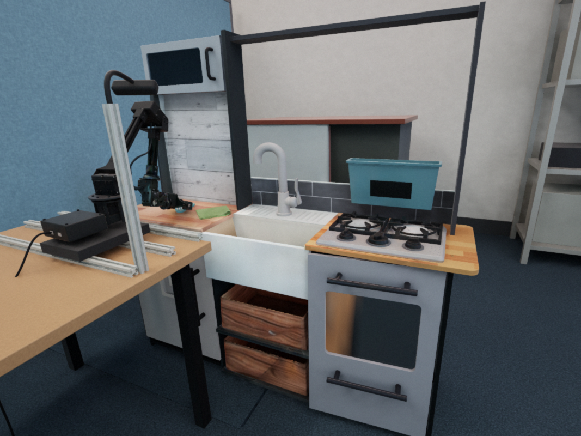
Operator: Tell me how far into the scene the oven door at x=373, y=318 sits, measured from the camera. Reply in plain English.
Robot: The z-distance from the camera to the oven door at x=373, y=318 is 83.6 centimetres.
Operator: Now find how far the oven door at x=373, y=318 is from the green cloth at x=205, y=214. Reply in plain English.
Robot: Going straight from the green cloth at x=205, y=214 to the oven door at x=373, y=318 covers 62.8 centimetres.
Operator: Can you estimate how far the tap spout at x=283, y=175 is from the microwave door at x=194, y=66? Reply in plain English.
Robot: The actual distance between the microwave door at x=194, y=66 and the tap spout at x=283, y=175 is close to 45.5 centimetres.
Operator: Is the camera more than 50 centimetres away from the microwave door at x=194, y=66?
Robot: yes
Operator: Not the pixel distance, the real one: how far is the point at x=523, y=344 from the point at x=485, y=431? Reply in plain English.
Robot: distance from the point at x=523, y=344 to the point at x=485, y=431 is roughly 48.7 centimetres
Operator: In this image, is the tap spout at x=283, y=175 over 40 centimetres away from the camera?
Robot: yes
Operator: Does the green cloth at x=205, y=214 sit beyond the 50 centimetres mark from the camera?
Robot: yes
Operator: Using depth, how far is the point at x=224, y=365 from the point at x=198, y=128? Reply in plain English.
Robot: The vector from the point at x=224, y=365 to the point at x=198, y=128 has a length of 85.5 centimetres.
